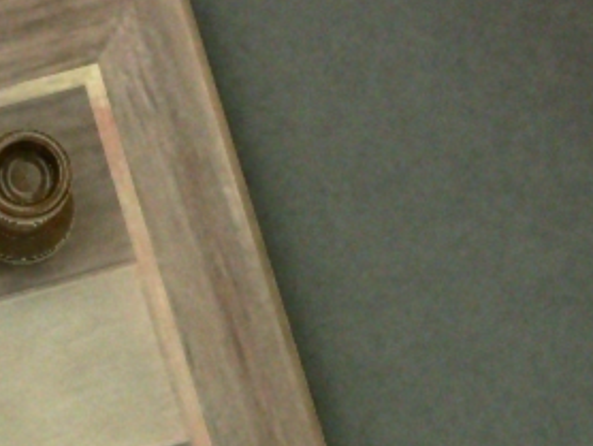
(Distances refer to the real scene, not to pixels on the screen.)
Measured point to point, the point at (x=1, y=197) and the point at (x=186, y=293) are 2 in apart.
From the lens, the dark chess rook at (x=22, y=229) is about 13 in away.
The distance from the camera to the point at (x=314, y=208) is 15 in.
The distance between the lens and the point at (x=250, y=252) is 13 in.
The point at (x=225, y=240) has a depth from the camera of 13 in.
